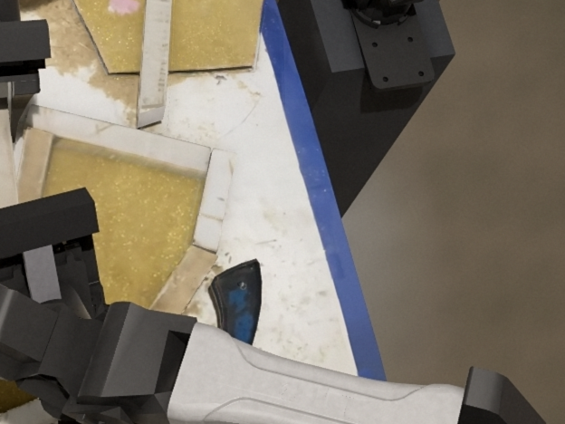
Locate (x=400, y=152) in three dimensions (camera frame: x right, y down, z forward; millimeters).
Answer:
(186, -93, 2059)

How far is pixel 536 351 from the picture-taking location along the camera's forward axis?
200.6 centimetres

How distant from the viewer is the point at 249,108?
1.30 metres

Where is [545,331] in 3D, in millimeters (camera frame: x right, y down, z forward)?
(408, 185, 2022)

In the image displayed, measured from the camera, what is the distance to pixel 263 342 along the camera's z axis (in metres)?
1.22

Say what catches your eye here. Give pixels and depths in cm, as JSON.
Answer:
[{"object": "long whitish-grey bar", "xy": [155, 112], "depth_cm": 123.8}]

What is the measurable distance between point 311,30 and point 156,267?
32.5 cm

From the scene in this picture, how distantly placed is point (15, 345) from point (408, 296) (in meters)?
1.19

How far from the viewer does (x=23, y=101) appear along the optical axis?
1103 mm

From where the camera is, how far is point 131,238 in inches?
48.24

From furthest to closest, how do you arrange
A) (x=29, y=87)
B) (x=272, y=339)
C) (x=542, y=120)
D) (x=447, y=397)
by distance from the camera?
(x=542, y=120) → (x=272, y=339) → (x=29, y=87) → (x=447, y=397)

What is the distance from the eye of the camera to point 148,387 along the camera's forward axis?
2.747 ft

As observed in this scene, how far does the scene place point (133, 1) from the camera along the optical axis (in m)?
1.30

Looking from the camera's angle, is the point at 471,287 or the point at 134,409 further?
the point at 471,287

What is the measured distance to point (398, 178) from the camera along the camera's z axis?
204.4 centimetres

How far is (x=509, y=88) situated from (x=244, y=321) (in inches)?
43.17

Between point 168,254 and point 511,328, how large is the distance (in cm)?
91.5

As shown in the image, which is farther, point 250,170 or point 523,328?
point 523,328
